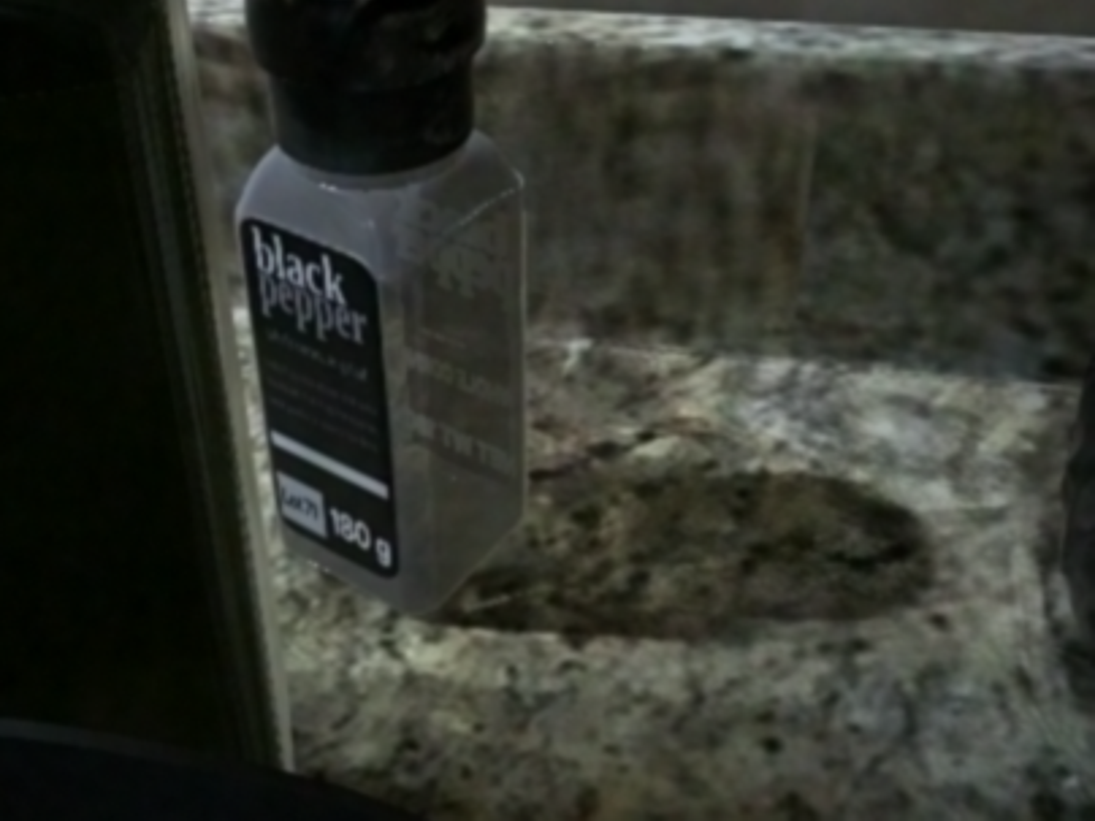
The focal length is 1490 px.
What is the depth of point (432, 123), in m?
0.321
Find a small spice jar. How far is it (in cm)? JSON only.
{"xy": [388, 63], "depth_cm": 30.6}
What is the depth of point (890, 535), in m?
0.405
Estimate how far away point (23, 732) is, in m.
0.177
